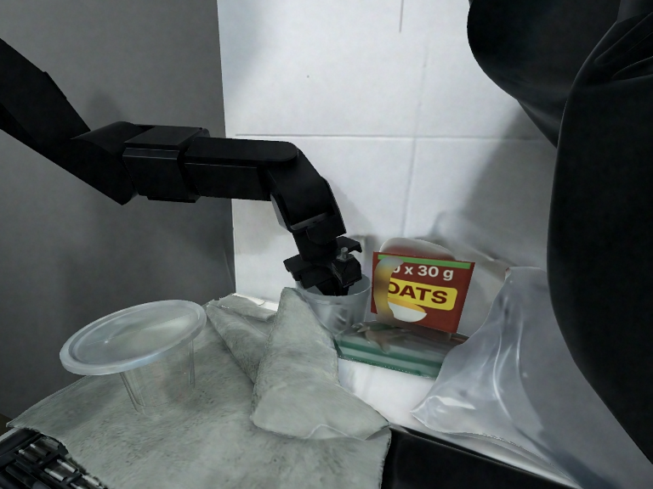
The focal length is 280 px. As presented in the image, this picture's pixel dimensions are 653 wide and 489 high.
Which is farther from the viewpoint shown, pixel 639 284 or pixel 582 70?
pixel 582 70

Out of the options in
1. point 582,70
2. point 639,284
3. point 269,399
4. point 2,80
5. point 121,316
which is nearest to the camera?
point 639,284

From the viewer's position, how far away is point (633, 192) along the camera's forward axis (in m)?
0.094

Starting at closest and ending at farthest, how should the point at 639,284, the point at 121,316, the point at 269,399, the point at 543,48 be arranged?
the point at 639,284 → the point at 543,48 → the point at 269,399 → the point at 121,316

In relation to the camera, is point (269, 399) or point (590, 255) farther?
point (269, 399)

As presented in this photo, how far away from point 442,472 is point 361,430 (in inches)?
2.94

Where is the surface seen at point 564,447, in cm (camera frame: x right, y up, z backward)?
(20.1, -17.2, -23.8)

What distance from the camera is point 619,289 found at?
4.08 inches

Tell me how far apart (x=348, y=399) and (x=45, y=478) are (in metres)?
0.252

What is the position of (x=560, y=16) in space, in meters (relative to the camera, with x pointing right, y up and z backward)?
(0.123, 0.120, -0.148)

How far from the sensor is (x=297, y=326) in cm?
36.3

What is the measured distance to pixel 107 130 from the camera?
39.5 centimetres

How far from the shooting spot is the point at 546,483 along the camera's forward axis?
0.780 ft

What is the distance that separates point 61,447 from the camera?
0.245m

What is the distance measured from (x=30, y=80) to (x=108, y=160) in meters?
0.151

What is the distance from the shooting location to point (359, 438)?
25.6cm

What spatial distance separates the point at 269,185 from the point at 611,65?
1.156 feet

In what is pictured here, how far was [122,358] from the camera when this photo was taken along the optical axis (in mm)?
235

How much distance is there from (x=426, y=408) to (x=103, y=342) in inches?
12.27

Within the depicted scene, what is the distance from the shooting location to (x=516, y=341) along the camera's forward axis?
28.1cm

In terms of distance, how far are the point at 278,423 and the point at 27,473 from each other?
0.198 metres

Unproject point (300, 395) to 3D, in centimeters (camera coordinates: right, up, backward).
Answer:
(-2.5, -14.6, -27.3)

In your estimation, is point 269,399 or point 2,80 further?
point 2,80
